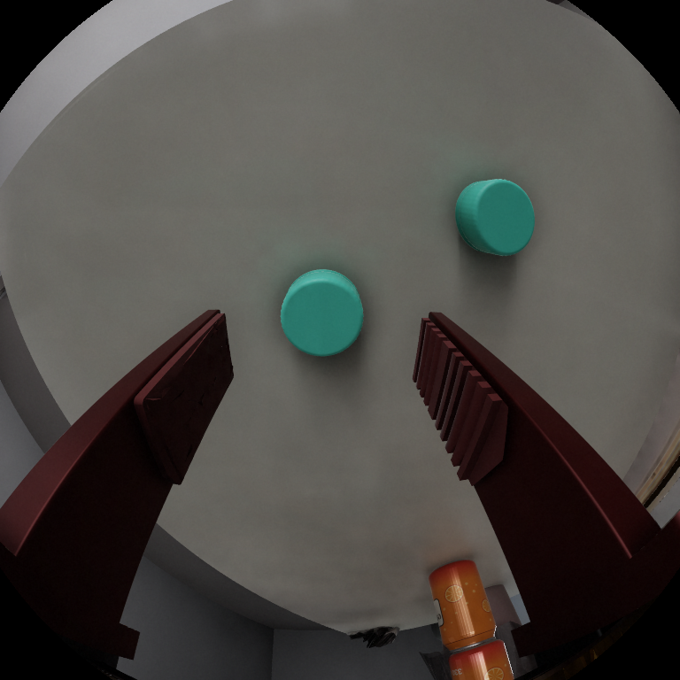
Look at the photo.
**Question:** depth from camera for the black crumpled bag near (383, 637)
Don't use digits.
**Answer:** forty-three centimetres

**Question:** depth from camera for pixel (220, 528)
Don't use digits.
**Answer:** twenty centimetres

**Question:** depth from camera for pixel (557, 200)
Don't use digits.
**Answer:** ten centimetres

**Question:** depth from camera for pixel (470, 149)
Don't use digits.
**Answer:** nine centimetres

**Question:** depth from camera for pixel (81, 257)
Don't use digits.
**Answer:** ten centimetres

**Question:** depth from camera for pixel (246, 140)
Don't use digits.
**Answer:** nine centimetres

**Question:** What's the spatial distance between pixel (246, 140) and the black crumpled bag near (383, 637)? Don't use digits.
**Answer:** ninety-four centimetres

